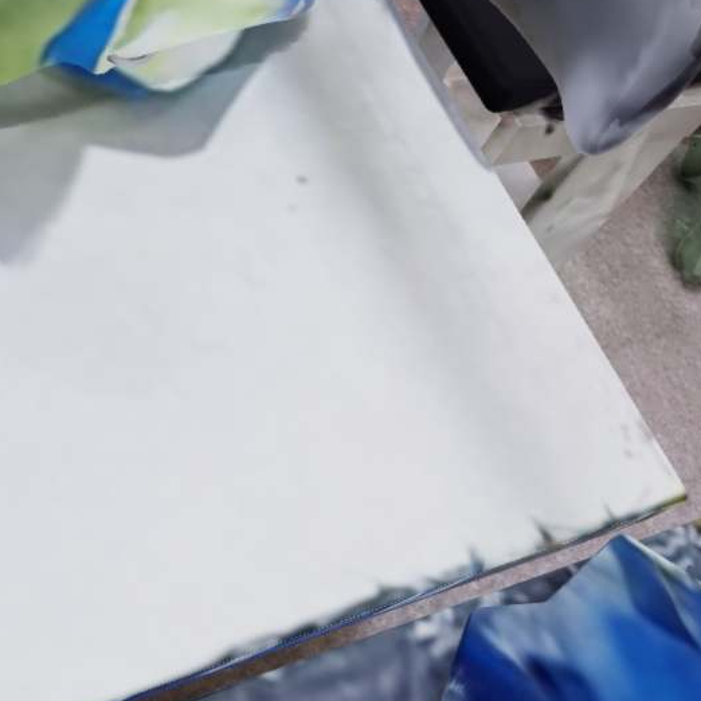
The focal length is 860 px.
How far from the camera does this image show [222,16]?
46.9 cm

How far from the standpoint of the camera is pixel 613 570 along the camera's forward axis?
1.347 feet

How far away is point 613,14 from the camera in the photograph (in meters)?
0.456

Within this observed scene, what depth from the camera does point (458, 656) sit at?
1.207 ft

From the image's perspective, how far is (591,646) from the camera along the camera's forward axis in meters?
0.369

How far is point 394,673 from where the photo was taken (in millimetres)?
357
